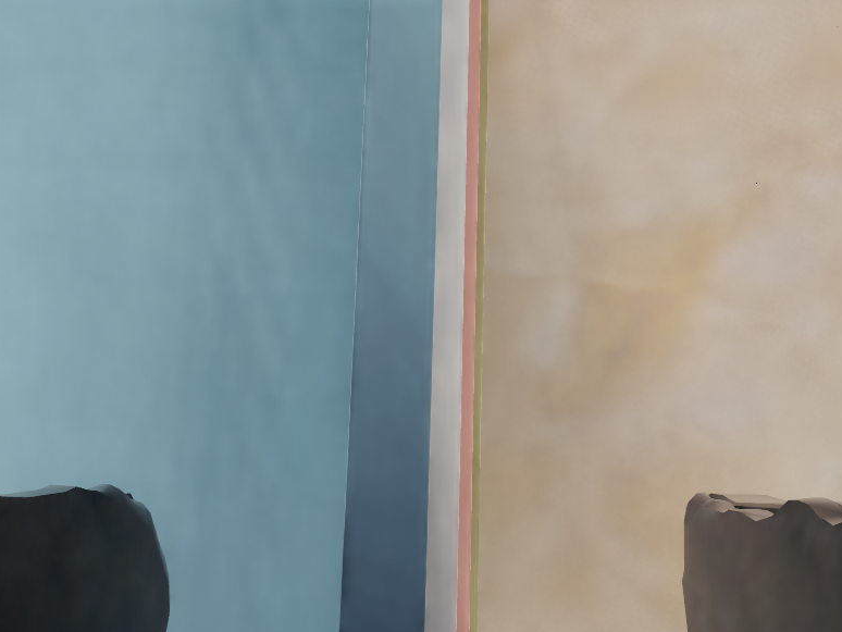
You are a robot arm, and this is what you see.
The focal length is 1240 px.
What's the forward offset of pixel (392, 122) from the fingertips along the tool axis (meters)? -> 0.022
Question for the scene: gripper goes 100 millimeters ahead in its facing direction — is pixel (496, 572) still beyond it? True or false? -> True.
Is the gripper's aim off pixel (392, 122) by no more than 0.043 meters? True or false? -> True.
